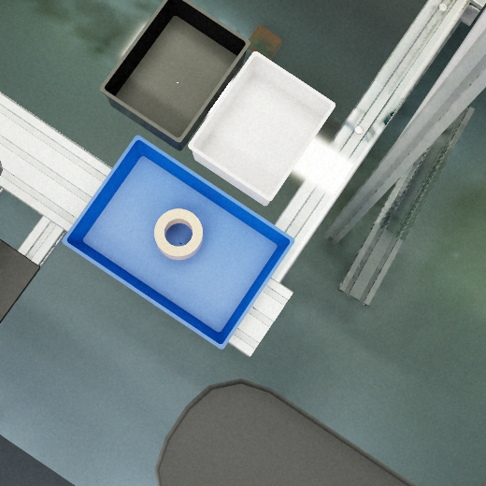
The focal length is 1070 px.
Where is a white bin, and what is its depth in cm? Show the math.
Pixel: (259, 83)
Edge pixels: (225, 179), (294, 76)
Span in the image = sqrt((294 - 225)^2 + (179 - 76)^2) = 124 px
Real span: about 14.2 cm
Distance = focal length * real span / span in the image = 1070 * 14.2 / 124 = 122.5 cm
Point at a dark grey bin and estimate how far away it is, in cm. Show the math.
Pixel: (166, 111)
Edge pixels: (137, 123), (212, 16)
Span in the image = sqrt((212 - 137)^2 + (123 - 16)^2) = 131 px
Real span: about 15.0 cm
Distance = focal length * real span / span in the image = 1070 * 15.0 / 131 = 122.5 cm
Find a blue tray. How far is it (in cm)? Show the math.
Pixel: (230, 268)
Edge pixels: (98, 187), (259, 295)
Span in the image = sqrt((259 - 98)^2 + (295 - 187)^2) = 194 px
Real span: about 22.2 cm
Distance = focal length * real span / span in the image = 1070 * 22.2 / 194 = 122.4 cm
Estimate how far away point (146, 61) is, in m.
1.276
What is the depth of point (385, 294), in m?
2.014
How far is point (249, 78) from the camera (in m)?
1.283
